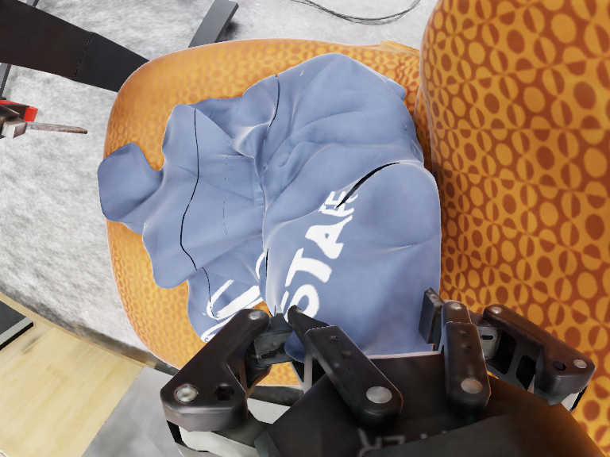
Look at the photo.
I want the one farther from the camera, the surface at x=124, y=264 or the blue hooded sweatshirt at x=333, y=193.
the surface at x=124, y=264

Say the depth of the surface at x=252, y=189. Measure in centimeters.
25.7cm

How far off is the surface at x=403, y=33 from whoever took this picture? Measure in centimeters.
75.2cm

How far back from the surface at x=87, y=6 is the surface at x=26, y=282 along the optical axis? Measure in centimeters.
26.3cm

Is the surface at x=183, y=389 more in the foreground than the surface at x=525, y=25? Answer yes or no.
yes

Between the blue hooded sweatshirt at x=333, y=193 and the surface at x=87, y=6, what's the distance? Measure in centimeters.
126.0cm

